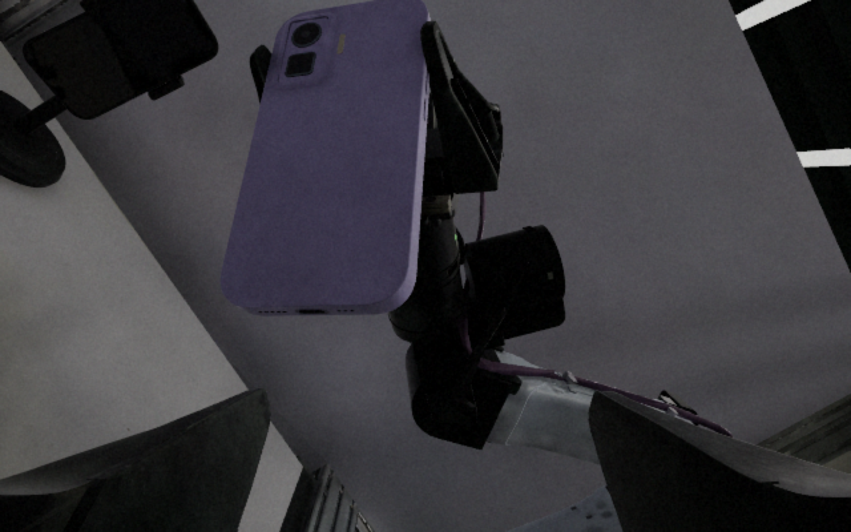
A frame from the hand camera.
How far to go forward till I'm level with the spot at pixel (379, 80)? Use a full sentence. Moving straight along its axis, the tool tip reaches the level of the spot at pixel (379, 80) after 0.133 m.
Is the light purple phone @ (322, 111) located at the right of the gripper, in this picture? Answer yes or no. no
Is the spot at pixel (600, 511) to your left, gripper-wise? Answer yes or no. no
